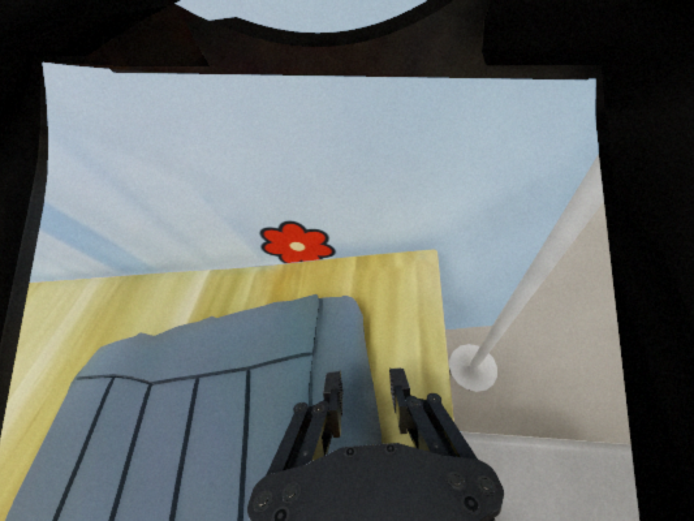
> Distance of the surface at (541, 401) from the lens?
75.4 cm
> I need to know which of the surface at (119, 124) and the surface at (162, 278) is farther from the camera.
The surface at (162, 278)
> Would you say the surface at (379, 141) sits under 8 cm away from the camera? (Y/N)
N
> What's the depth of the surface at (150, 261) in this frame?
31.1 cm
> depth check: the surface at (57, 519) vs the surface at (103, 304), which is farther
The surface at (103, 304)
